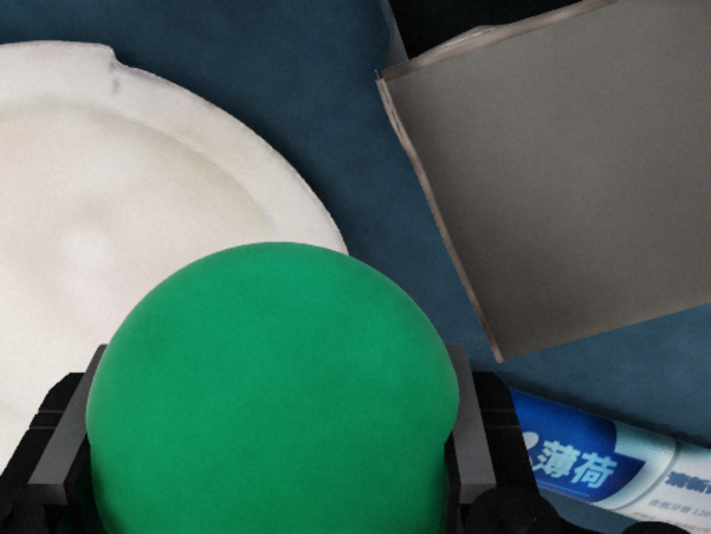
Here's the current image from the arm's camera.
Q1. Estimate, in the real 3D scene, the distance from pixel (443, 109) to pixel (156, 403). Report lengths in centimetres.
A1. 9.8

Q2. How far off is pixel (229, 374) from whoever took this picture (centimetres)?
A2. 10.3

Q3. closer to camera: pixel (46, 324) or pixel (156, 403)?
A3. pixel (156, 403)

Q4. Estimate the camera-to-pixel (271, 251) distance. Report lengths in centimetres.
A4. 12.1

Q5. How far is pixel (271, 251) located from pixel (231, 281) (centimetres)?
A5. 1.1

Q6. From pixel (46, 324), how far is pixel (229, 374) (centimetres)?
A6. 23.7

